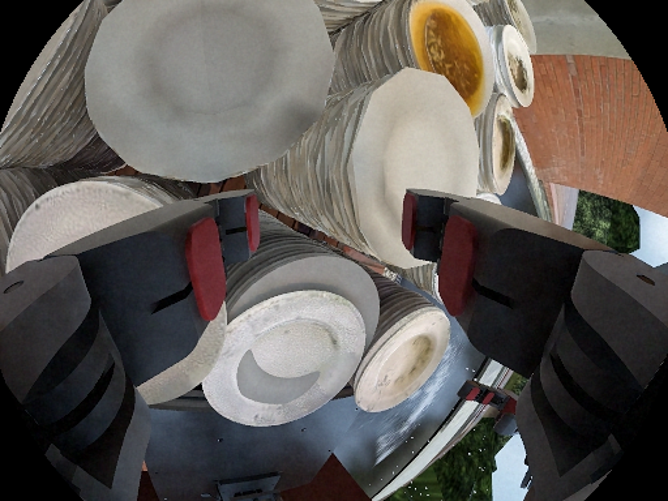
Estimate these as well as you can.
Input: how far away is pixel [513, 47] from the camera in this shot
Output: 35.0 cm
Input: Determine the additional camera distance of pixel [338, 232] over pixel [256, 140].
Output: 9.4 cm
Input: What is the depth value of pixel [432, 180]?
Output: 28.4 cm
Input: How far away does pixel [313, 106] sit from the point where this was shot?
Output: 20.5 cm
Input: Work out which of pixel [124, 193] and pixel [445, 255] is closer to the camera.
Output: Pixel [445, 255]
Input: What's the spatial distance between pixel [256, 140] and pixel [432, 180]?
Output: 21.4 cm
